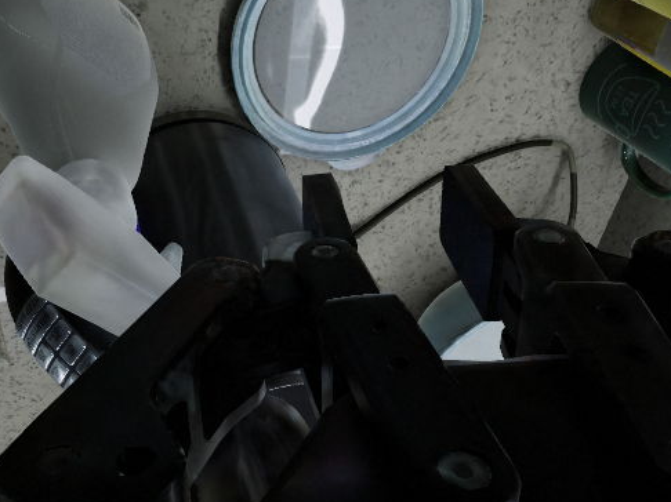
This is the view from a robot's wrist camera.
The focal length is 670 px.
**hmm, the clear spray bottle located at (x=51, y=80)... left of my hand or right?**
Looks like left.

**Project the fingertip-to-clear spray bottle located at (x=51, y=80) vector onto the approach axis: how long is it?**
Approximately 129 millimetres.

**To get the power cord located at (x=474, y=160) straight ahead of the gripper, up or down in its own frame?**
Go down.

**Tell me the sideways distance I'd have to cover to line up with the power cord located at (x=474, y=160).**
It comes to 170 millimetres right.

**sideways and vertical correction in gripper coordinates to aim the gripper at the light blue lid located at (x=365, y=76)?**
Shift 61 millimetres right and 57 millimetres down.

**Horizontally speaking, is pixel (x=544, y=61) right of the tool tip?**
yes

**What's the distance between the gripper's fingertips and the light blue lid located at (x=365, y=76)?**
Estimated at 357 millimetres.

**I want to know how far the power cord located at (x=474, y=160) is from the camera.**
Around 581 millimetres.

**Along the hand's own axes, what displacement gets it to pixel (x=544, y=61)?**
The gripper should go 215 millimetres right, 56 millimetres down and 389 millimetres forward.

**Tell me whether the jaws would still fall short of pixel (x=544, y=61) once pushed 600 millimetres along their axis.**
no

